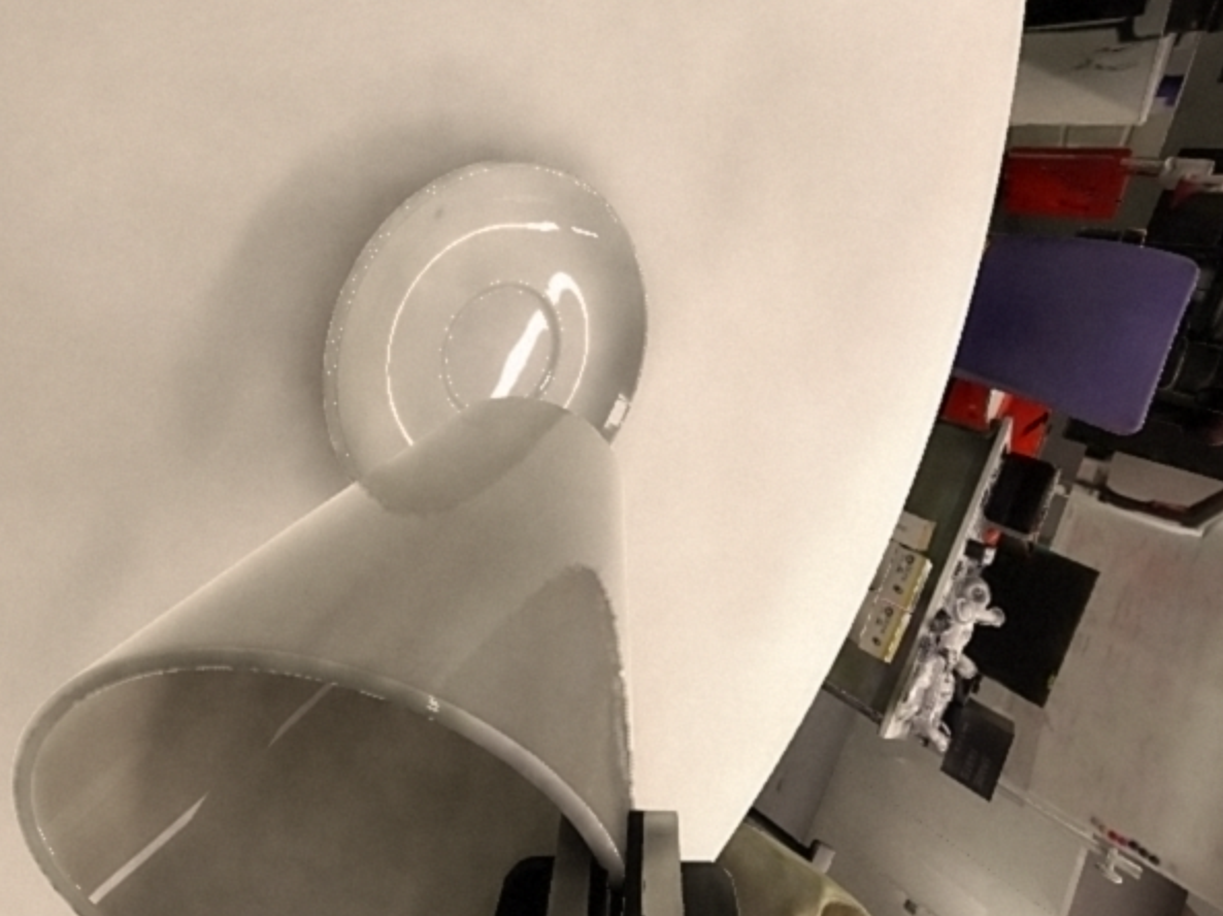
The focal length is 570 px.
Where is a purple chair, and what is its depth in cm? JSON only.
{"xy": [1087, 320], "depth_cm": 143.7}
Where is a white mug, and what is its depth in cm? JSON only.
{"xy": [376, 648], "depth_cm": 6.6}
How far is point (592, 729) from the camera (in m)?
0.08
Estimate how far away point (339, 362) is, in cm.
16.3
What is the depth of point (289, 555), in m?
0.08
